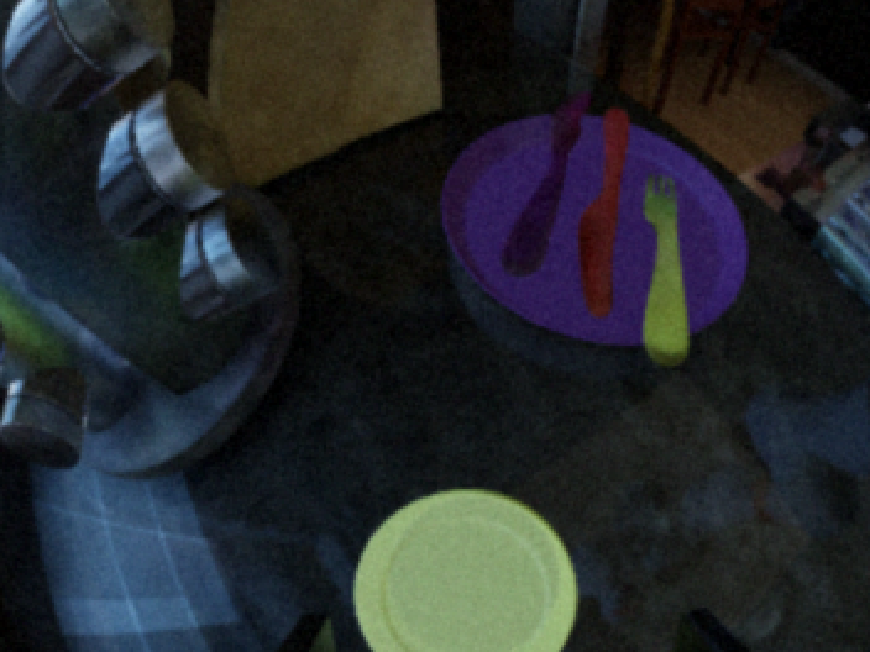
the red orange utensil at x=616, y=139 forward offset from the jaw tips along the gripper's pointing direction	16.0 cm
the surface at x=433, y=171 forward offset from the jaw tips along the gripper's pointing direction	17.3 cm
the surface at x=196, y=628 forward offset from the jaw tips along the gripper's pointing direction	4.9 cm
the surface at x=25, y=468 forward offset from the jaw tips along the gripper's pointing direction	7.1 cm
sideways move to the red orange utensil at x=616, y=139	8.2 cm to the right
the surface at x=196, y=628 L/R of the jaws	Left
side shift to align with the surface at x=433, y=171	4.2 cm to the left
the surface at x=25, y=468 sideways correction	31.7 cm to the left
